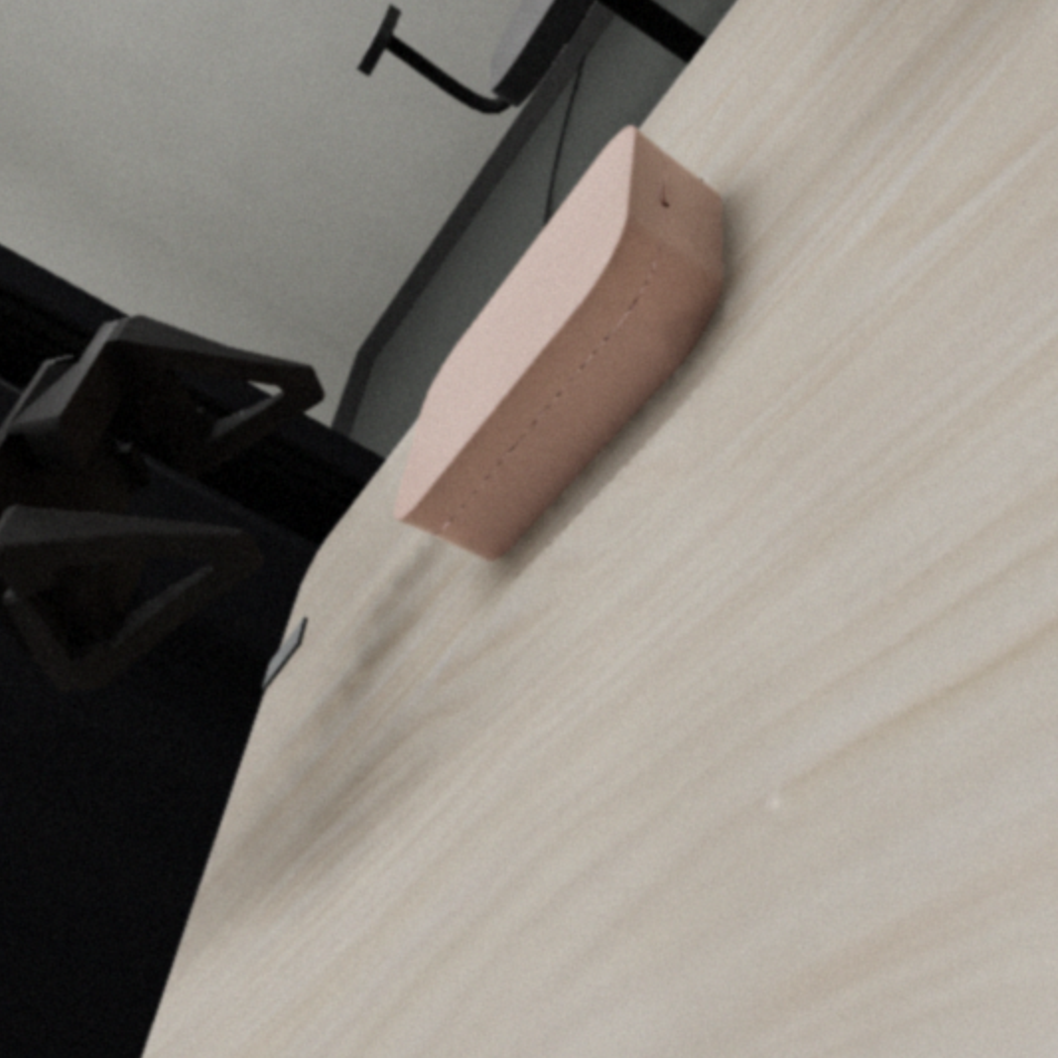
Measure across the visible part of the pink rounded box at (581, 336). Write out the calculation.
Real size ≈ 13.0 cm
Edges: (432, 535), (701, 178)
Size in pixels = sqrt((701 - 432)^2 + (535 - 178)^2) = 447 px
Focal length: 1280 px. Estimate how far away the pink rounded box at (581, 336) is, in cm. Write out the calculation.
Depth = focal length * real size / size in pixels = 1280 * 13.0 / 447 = 37.2 cm
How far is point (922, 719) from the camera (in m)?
0.18
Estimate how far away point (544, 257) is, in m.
0.39
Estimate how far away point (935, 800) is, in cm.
17.4
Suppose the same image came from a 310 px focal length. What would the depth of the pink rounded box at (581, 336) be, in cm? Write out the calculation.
Depth = focal length * real size / size in pixels = 310 * 13.0 / 447 = 9.0 cm
